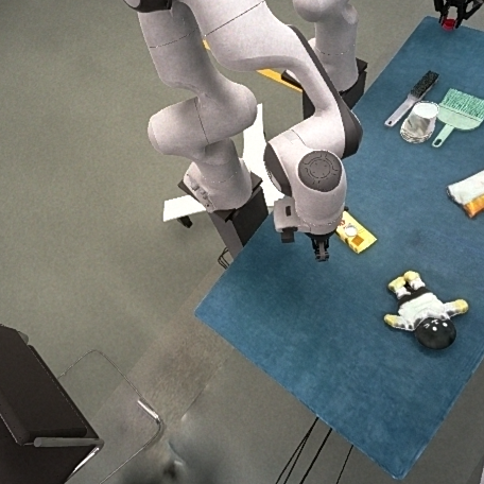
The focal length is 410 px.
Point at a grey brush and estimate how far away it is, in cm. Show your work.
Pixel: (422, 85)
Endpoints: (387, 127), (436, 72)
Apparent size = sqrt((436 - 387)**2 + (127 - 72)**2) = 74 px
Real size ~ 21.0 cm
Distance = focal length * real size / apparent size = 410 * 21.0 / 74 = 116.4 cm
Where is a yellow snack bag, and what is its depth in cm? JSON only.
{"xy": [359, 245], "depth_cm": 106.1}
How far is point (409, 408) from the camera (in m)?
0.91
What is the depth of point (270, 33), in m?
0.64
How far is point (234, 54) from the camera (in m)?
0.65
